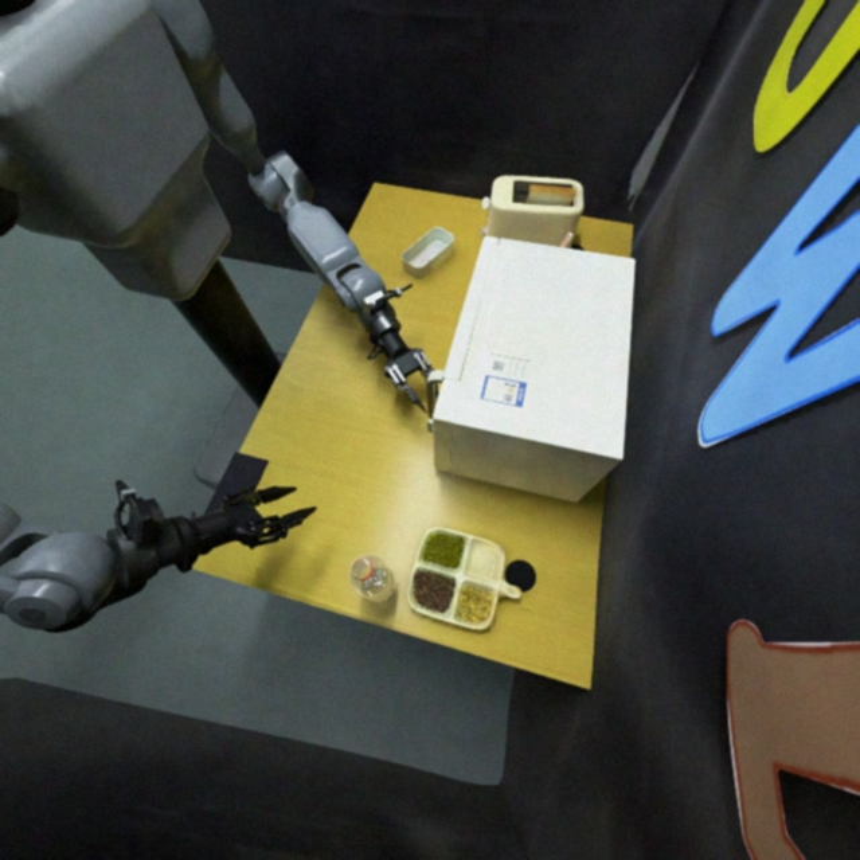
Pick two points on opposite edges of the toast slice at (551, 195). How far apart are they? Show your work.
Physical size ≈ 11.1 cm
Edge pixels: (528, 193), (574, 197)
Size in pixels = sqrt((574 - 528)^2 + (197 - 193)^2) = 46 px
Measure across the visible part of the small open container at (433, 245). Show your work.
Physical size ≈ 17.2 cm
Edge pixels: (405, 272), (450, 233)
Size in pixels = sqrt((450 - 405)^2 + (272 - 233)^2) = 60 px
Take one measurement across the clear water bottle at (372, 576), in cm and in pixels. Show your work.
Physical size ≈ 6.2 cm
Edge pixels: (357, 592), (386, 563)
Size in pixels = sqrt((386 - 357)^2 + (592 - 563)^2) = 41 px
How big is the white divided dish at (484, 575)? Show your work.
Physical size ≈ 20.2 cm
Edge pixels: (414, 565), (519, 595)
Size in pixels = sqrt((519 - 414)^2 + (595 - 565)^2) = 109 px
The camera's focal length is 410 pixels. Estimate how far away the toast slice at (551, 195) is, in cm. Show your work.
Distance from the camera = focal length * physical size / size in pixels = 410 * 11.1 / 46 = 98.9 cm
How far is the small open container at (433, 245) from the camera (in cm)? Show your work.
Distance from the camera = focal length * physical size / size in pixels = 410 * 17.2 / 60 = 117.5 cm
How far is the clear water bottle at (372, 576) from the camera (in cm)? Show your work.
Distance from the camera = focal length * physical size / size in pixels = 410 * 6.2 / 41 = 62.0 cm
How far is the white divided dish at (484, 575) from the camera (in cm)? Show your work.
Distance from the camera = focal length * physical size / size in pixels = 410 * 20.2 / 109 = 76.0 cm
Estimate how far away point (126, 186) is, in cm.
57.4
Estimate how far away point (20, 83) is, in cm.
44.1
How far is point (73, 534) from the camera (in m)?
0.467
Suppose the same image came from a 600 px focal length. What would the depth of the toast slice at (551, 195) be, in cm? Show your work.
Distance from the camera = focal length * physical size / size in pixels = 600 * 11.1 / 46 = 144.8 cm
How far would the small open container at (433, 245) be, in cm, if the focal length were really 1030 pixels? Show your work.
Distance from the camera = focal length * physical size / size in pixels = 1030 * 17.2 / 60 = 295.3 cm
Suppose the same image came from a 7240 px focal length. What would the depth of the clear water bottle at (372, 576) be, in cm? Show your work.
Distance from the camera = focal length * physical size / size in pixels = 7240 * 6.2 / 41 = 1094.8 cm
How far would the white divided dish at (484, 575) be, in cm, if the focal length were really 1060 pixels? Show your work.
Distance from the camera = focal length * physical size / size in pixels = 1060 * 20.2 / 109 = 196.4 cm
